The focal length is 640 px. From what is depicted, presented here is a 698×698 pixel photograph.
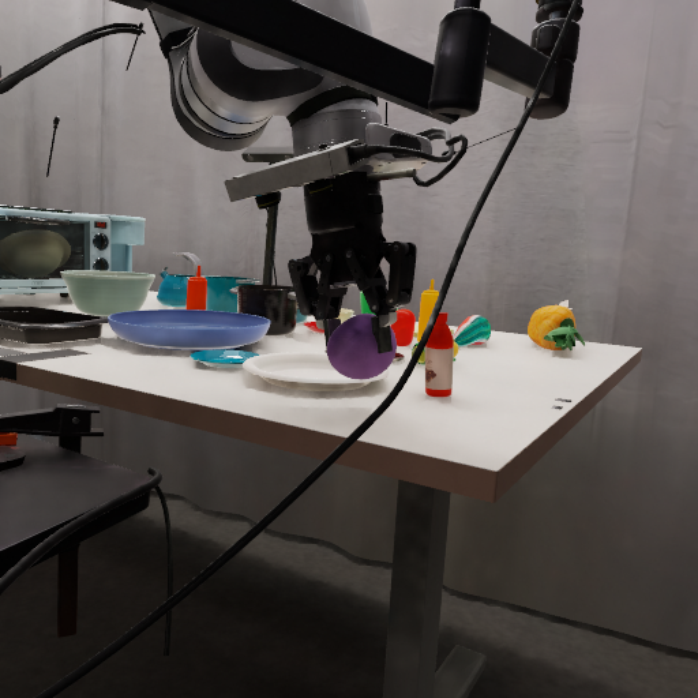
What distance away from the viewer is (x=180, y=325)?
1.112 metres

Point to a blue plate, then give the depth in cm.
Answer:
(202, 333), 89.7 cm

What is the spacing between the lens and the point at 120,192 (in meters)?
2.241

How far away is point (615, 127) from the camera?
57.98 inches

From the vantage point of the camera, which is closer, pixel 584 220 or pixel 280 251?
pixel 584 220

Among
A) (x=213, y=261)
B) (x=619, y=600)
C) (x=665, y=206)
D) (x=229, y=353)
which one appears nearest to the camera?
(x=229, y=353)

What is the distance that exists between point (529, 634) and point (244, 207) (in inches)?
57.63

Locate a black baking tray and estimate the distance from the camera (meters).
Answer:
[90,327], 0.970 meters

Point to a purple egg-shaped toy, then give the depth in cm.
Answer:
(345, 345), 60.3 cm

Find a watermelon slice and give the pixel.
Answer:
(468, 334)

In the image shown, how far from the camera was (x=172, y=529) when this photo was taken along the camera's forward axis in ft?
6.773

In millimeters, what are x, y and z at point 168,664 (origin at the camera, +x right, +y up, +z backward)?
(-400, -699, -1410)

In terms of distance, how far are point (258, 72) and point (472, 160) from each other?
1.188 metres

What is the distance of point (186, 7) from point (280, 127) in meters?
1.596

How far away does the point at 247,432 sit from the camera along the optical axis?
60.8cm

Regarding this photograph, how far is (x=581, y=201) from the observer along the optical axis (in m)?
1.521

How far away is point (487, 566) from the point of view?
1.714 m

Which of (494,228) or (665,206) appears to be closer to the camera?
(665,206)

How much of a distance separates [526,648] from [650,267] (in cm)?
95.5

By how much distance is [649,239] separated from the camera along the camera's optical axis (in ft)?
4.820

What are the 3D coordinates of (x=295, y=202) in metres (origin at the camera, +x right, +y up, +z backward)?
(-0.159, 0.434, -1.883)
